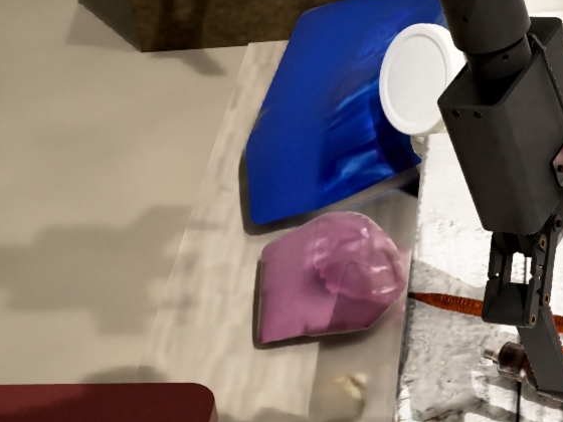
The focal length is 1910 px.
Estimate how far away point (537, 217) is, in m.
1.13
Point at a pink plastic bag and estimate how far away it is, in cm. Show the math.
Pixel: (348, 289)
Endpoints: (260, 282), (403, 264)
Apparent span = sqrt((403 - 260)^2 + (282 - 264)^2) = 144 px
Actual span: about 13.8 cm
Depth = focal length * actual span / apparent span = 1910 * 13.8 / 144 = 183.0 cm
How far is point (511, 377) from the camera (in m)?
1.28
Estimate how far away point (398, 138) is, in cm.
195.1
